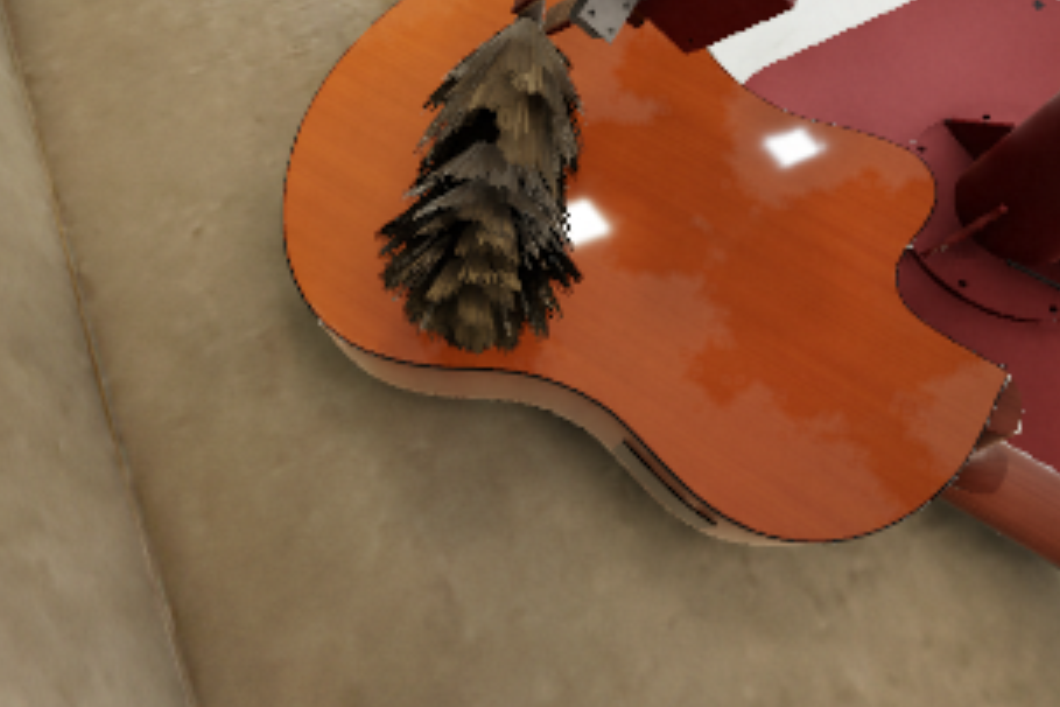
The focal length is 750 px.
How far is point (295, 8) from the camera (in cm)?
73.3
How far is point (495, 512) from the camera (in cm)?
55.4
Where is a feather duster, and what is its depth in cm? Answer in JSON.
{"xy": [481, 274], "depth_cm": 36.8}
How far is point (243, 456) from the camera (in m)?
0.579
